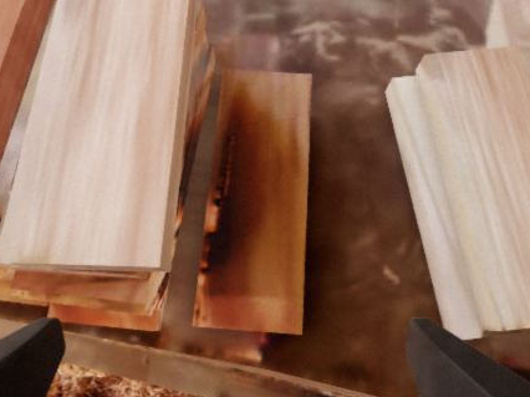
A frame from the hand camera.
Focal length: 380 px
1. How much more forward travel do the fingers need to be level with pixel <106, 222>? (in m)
~0.077 m
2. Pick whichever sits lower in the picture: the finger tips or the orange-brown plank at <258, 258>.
the finger tips
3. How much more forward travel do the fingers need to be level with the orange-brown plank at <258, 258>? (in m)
~0.154 m
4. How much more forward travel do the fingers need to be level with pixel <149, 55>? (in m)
~0.129 m
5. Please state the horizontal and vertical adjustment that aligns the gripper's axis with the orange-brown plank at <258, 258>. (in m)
right: 0.004 m and down: 0.060 m
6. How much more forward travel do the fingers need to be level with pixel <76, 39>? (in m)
~0.135 m
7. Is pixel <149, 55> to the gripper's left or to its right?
left
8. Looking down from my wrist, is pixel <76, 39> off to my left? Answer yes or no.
yes
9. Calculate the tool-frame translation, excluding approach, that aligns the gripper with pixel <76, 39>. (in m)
left: 0.091 m and up: 0.078 m
